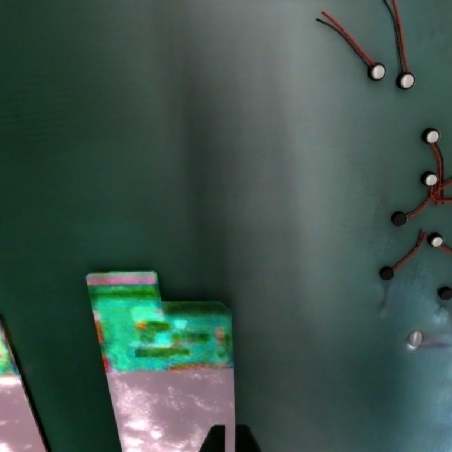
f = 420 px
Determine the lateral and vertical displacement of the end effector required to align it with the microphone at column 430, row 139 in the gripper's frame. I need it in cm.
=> right: 4.9 centimeters; up: 7.1 centimeters
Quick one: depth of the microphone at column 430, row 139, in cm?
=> about 10.1 centimeters
